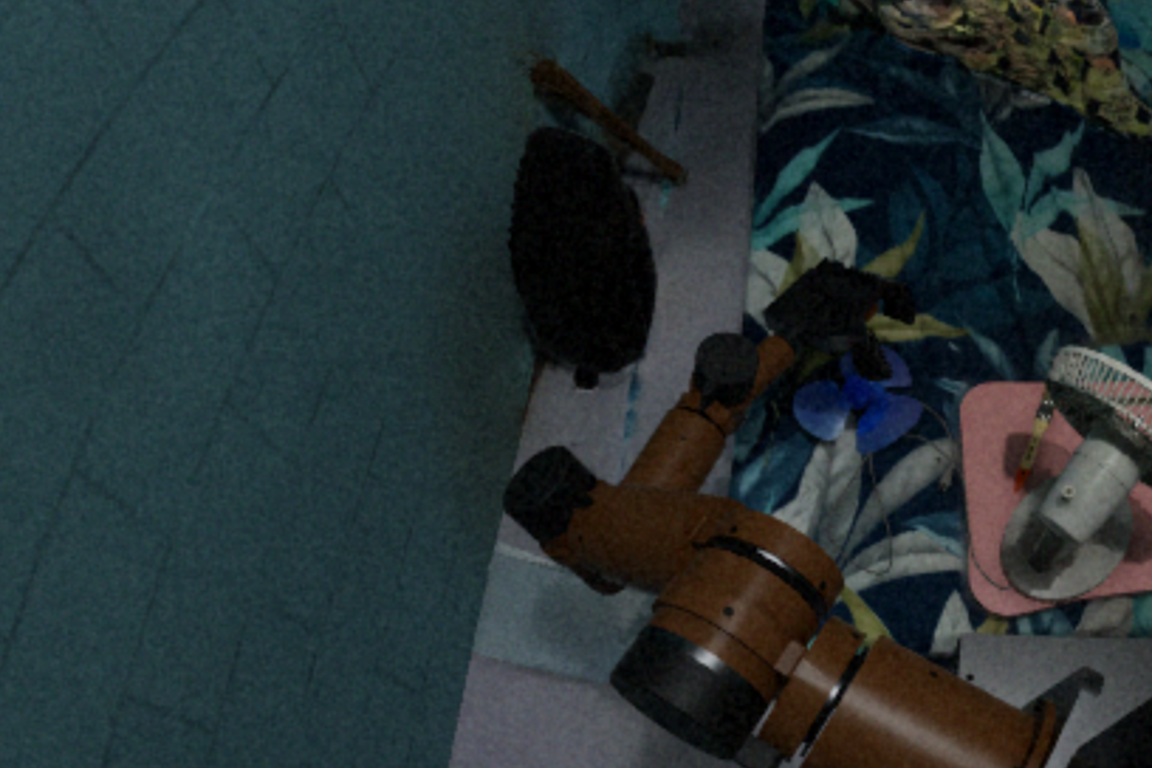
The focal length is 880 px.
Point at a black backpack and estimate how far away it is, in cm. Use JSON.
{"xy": [597, 252], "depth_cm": 158.9}
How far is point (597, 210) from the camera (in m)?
1.566
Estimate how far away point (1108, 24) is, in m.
1.667
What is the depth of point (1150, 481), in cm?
104.2
